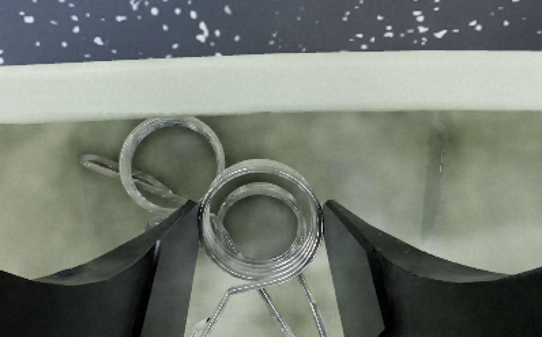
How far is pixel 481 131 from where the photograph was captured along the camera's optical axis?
175mm

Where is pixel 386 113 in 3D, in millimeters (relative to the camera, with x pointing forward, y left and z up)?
(201, -70, 35)

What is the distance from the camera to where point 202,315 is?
23.6cm

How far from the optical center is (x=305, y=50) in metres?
0.194

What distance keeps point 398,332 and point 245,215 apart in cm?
14.6

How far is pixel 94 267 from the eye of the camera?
77mm

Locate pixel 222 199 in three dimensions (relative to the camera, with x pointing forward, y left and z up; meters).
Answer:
(0.213, 0.034, -0.020)

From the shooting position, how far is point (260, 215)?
21.7 cm

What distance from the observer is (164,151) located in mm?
202

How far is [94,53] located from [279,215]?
0.517ft

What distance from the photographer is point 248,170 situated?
0.138m

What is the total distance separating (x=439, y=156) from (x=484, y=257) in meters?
0.063

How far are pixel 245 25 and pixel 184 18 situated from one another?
1.46 inches

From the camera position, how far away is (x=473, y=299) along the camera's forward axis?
0.169 ft
